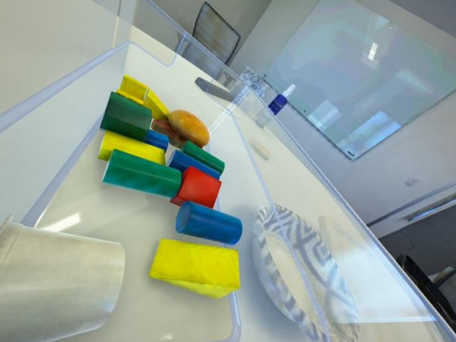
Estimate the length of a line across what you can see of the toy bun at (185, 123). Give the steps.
Actual size ≈ 7.1 cm
Edges: (172, 110), (207, 145)
Size in pixels = √((207 - 172)² + (145 - 110)²) = 49 px
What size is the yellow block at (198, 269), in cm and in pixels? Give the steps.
Actual size ≈ 6.5 cm
Edges: (152, 263), (239, 276)
Size in pixels = √((239 - 152)² + (276 - 263)²) = 88 px
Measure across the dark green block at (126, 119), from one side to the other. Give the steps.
Actual size ≈ 3.7 cm
Edges: (121, 134), (133, 101)
Size in pixels = √((133 - 121)² + (134 - 101)²) = 35 px
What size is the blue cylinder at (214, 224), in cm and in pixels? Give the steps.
Actual size ≈ 6.4 cm
Edges: (176, 215), (241, 231)
Size in pixels = √((241 - 176)² + (231 - 215)²) = 67 px
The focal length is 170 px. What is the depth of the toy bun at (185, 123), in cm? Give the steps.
Depth = focal length × actual size / size in pixels = 170 × 7.1 / 49 = 24.6 cm
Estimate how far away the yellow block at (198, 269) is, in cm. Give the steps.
Depth = focal length × actual size / size in pixels = 170 × 6.5 / 88 = 12.6 cm
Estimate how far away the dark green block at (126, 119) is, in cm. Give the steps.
Depth = focal length × actual size / size in pixels = 170 × 3.7 / 35 = 18.0 cm
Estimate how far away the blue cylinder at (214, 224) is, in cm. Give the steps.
Depth = focal length × actual size / size in pixels = 170 × 6.4 / 67 = 16.2 cm
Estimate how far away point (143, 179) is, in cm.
14.4
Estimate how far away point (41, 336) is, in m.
0.06
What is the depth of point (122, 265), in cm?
8.3
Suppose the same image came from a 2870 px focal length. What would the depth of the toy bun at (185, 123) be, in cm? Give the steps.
Depth = focal length × actual size / size in pixels = 2870 × 7.1 / 49 = 415.9 cm
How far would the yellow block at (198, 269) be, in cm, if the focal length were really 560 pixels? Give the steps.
Depth = focal length × actual size / size in pixels = 560 × 6.5 / 88 = 41.4 cm
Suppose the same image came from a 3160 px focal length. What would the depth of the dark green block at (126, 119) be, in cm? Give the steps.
Depth = focal length × actual size / size in pixels = 3160 × 3.7 / 35 = 334.1 cm
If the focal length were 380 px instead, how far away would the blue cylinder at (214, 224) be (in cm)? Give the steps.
Depth = focal length × actual size / size in pixels = 380 × 6.4 / 67 = 36.3 cm
